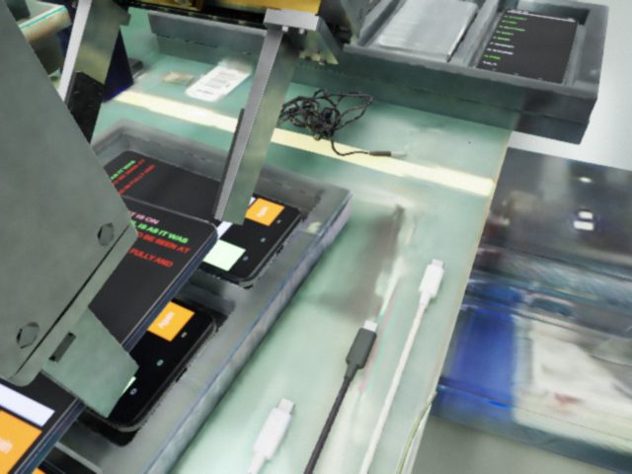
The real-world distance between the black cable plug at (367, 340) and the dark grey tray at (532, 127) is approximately 26 cm.
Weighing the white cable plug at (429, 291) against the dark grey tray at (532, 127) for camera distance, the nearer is the white cable plug.
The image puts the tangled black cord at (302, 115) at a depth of 40 cm.
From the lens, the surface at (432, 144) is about 42 cm away.
